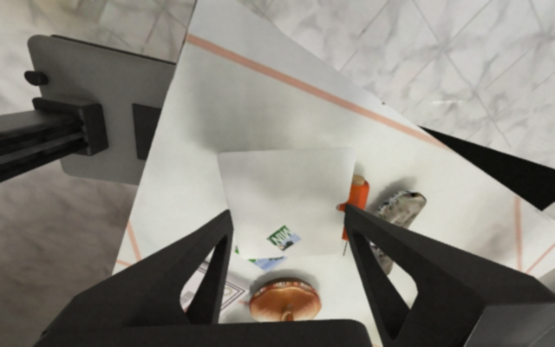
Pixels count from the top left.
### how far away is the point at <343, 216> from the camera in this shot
I'd say 12.0 centimetres.

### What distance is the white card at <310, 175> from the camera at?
Close to 10.7 centimetres.

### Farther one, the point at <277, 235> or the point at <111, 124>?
My answer is the point at <111, 124>.

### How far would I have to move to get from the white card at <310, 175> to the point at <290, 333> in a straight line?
Just about 7.6 centimetres.

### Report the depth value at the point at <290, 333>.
It's 3.9 centimetres away.

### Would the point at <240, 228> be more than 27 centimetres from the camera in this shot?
No

